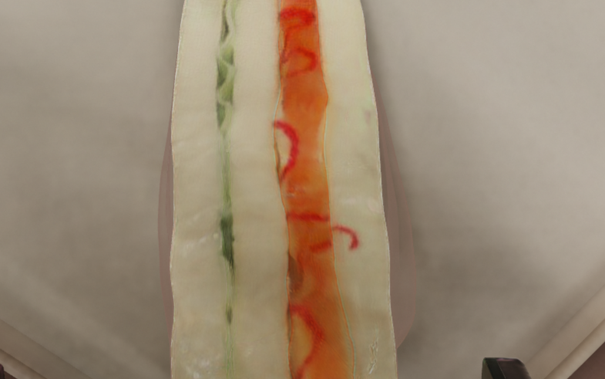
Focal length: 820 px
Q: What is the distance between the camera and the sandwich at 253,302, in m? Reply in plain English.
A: Measured from the camera, the sandwich at 253,302 is 0.18 m away.
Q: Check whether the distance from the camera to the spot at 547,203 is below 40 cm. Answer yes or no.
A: Yes
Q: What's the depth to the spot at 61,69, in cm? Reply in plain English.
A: The spot at 61,69 appears at a camera distance of 24 cm.
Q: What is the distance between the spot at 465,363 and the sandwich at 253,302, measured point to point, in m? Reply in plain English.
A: From the spot at 465,363 to the sandwich at 253,302 it is 0.12 m.
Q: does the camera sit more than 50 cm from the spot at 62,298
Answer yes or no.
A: No
